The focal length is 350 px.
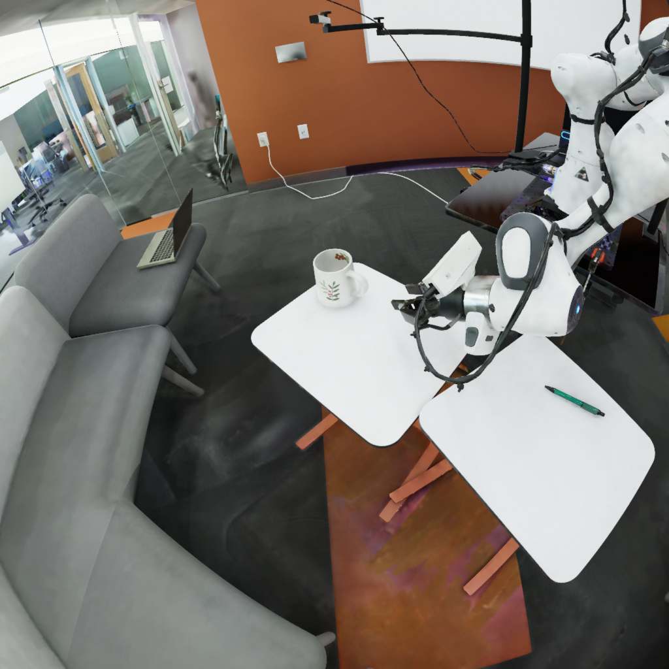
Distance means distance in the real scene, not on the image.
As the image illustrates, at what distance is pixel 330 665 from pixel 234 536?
565mm

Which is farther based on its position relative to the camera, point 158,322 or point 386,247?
point 386,247

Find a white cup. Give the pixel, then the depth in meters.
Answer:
(333, 277), 0.740 meters

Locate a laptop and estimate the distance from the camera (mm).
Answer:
[160,251], 1421 mm

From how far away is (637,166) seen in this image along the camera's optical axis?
262 millimetres

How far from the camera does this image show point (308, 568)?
0.959 m

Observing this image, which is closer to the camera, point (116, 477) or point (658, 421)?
point (116, 477)

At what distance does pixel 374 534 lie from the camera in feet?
3.317

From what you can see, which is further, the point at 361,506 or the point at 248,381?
the point at 248,381

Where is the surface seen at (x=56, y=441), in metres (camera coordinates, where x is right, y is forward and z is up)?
(-0.905, 0.840, -0.348)

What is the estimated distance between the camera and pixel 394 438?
1.916 ft

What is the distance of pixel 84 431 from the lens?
2.816 feet

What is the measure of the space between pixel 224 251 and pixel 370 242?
37.46 inches

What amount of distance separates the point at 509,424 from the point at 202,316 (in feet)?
5.348

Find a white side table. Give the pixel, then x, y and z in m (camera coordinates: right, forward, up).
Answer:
[587, 482], at (0.443, 0.457, -0.259)

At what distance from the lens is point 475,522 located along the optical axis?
976 mm

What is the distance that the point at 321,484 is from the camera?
45.28 inches

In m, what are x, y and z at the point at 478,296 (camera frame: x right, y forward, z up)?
(0.218, 0.493, 0.057)

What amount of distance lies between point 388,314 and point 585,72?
69.6 cm

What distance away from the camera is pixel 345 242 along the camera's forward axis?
2031 millimetres
